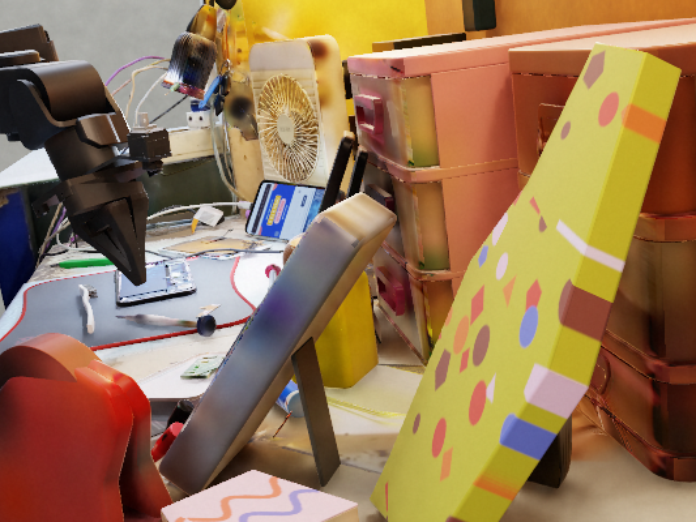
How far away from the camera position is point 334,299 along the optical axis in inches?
18.50

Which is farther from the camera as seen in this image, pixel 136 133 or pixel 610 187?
pixel 136 133

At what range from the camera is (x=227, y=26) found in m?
1.176

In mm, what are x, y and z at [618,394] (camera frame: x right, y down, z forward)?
(143, 71, 468)

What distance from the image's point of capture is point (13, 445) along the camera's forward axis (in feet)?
1.381

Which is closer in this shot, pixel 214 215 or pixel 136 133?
pixel 136 133

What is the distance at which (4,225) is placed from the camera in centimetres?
122.9

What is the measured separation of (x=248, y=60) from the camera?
1.173 meters

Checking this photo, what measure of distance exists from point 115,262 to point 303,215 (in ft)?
0.972

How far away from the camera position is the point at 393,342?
2.233 ft

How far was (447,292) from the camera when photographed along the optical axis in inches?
23.47

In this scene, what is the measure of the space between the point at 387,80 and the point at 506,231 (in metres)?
0.217

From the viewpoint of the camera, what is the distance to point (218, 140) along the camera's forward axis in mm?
1250

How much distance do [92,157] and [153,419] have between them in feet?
0.990

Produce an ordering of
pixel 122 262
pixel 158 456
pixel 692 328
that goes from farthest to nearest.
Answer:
1. pixel 122 262
2. pixel 158 456
3. pixel 692 328

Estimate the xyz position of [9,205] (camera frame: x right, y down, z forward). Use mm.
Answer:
(-463, -76, 1225)

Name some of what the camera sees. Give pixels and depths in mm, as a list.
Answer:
- yellow spotted panel (507, 304): 359 mm
- green circuit boards (195, 372): 618 mm
- grey slanted slab (304, 287): 436 mm

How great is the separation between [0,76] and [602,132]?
2.035 ft
